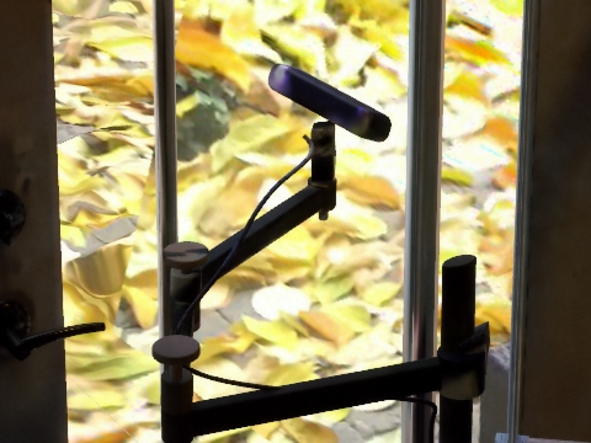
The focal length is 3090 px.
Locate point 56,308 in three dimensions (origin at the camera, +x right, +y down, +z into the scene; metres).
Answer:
(-0.270, 0.098, 3.480)

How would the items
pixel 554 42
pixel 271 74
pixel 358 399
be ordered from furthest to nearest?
pixel 554 42, pixel 271 74, pixel 358 399

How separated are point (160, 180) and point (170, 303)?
349 millimetres

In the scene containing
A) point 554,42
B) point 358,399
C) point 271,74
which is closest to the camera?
point 358,399

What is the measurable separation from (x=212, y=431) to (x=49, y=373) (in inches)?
18.87

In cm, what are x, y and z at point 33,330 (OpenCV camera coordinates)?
(-29.5, 12.3, 347.7)

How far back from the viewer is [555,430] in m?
3.981

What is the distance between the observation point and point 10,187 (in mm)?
3381

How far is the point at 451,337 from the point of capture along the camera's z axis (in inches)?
123.54

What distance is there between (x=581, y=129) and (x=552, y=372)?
0.337 meters

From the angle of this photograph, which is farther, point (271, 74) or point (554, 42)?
point (554, 42)

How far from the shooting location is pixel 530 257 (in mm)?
3834

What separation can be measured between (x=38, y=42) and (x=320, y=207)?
1.154 ft

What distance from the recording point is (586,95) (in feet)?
12.381

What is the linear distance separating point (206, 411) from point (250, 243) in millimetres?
242

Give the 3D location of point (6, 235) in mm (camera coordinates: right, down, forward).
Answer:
(-314, 15, 3364)

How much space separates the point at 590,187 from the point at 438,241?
0.729 ft

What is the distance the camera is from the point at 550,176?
379.7cm

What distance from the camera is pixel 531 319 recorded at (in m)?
3.878

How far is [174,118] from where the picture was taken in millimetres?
3465

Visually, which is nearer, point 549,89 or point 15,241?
point 15,241

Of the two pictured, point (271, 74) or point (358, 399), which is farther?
point (271, 74)

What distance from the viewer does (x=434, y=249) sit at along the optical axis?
12.284ft
